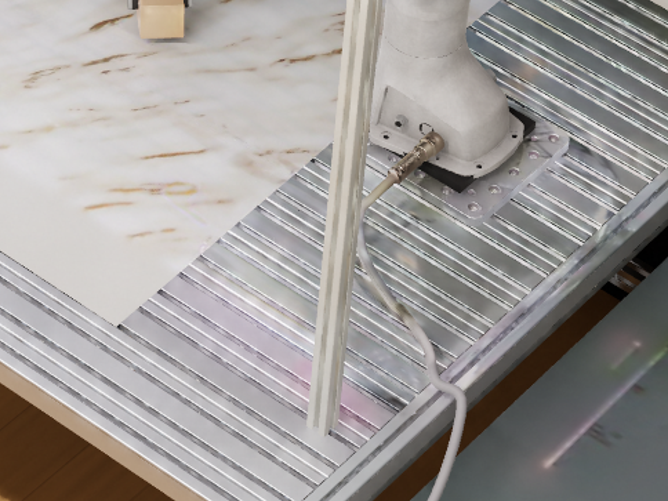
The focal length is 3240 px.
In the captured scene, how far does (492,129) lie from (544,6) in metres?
0.357

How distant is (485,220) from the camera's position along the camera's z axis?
169.32 inches

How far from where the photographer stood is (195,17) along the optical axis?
14.913 feet

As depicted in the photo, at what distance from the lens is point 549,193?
434.8cm

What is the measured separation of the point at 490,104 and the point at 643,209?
0.253m

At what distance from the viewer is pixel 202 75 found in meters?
4.463

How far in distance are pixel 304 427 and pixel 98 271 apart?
1.201 ft

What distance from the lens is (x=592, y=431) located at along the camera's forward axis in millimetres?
4190

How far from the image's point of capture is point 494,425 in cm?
418.5

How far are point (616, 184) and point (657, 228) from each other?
0.301ft

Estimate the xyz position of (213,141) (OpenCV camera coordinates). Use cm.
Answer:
(-16.3, -14.7, 437.3)

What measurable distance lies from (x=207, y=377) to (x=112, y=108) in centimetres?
50.2

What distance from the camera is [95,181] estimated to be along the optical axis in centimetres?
430.4

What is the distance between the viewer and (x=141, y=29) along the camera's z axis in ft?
14.672

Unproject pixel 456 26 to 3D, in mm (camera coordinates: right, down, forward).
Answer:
(160, -294, 4251)

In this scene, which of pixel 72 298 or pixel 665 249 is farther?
pixel 665 249

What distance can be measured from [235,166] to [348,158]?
0.679m

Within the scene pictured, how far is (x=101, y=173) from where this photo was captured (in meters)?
4.316

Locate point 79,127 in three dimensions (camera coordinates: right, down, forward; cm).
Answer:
(-34.3, -16.5, 437.4)
